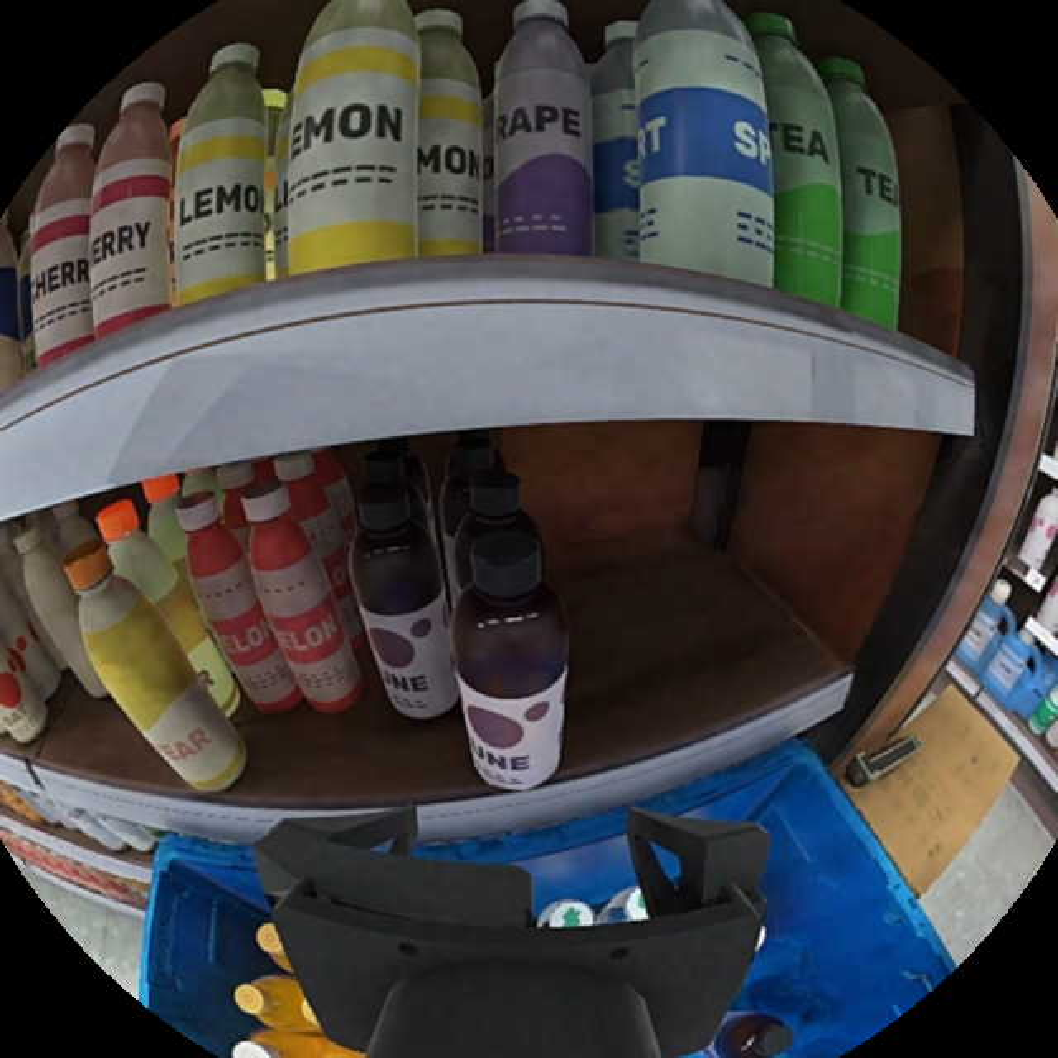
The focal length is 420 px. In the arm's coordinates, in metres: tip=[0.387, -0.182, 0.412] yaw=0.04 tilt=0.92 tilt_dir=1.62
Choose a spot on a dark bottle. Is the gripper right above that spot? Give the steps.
Dark bottle: pixel (511, 671)
Spot straight below the gripper: (529, 934)
Offset right in the picture ≈ -0.005 m
Offset up in the picture ≈ 0.070 m
Picture right, in the arm's axes = (cos(yaw), sin(yaw)) = (cos(0.04), sin(0.04)) = (0.999, 0.040)
Picture up, in the arm's axes = (-sin(yaw), cos(yaw)) = (-0.040, 0.999)
Move = offset right · picture right + offset up · picture up = -0.005 · (0.999, 0.040) + 0.070 · (-0.040, 0.999) = (-0.008, 0.070) m
Target = tip + move = (0.387, -0.182) + (-0.008, 0.070) = (0.379, -0.112) m
Length of the move = √((-0.008)² + 0.070²) = 0.070 m
Lined up (within 0.02 m)? 0.070 ≥ 0.02, so no
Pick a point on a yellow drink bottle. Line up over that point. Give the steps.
Yellow drink bottle: pixel (177, 711)
Spot straight below the gripper: (529, 934)
Offset right in the picture ≈ -0.235 m
Offset up in the picture ≈ 0.045 m
Picture right, in the arm's axes = (cos(yaw), sin(yaw)) = (cos(0.04), sin(0.04)) = (0.999, 0.040)
Picture up, in the arm's axes = (-sin(yaw), cos(yaw)) = (-0.040, 0.999)
Move = offset right · picture right + offset up · picture up = -0.235 · (0.999, 0.040) + 0.045 · (-0.040, 0.999) = (-0.237, 0.036) m
Target = tip + move = (0.387, -0.182) + (-0.237, 0.036) = (0.150, -0.146) m
Length of the move = √((-0.237)² + 0.036²) = 0.240 m
Lined up before moving (within 0.02 m)? 0.240 ≥ 0.02, so no
